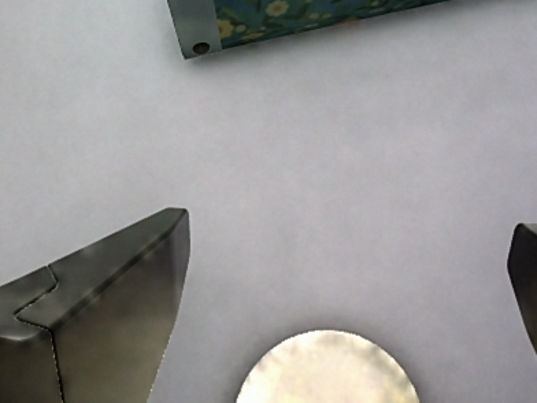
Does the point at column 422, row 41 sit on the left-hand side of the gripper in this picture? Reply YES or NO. NO
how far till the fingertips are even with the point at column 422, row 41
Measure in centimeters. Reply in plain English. 12.9 cm ahead.
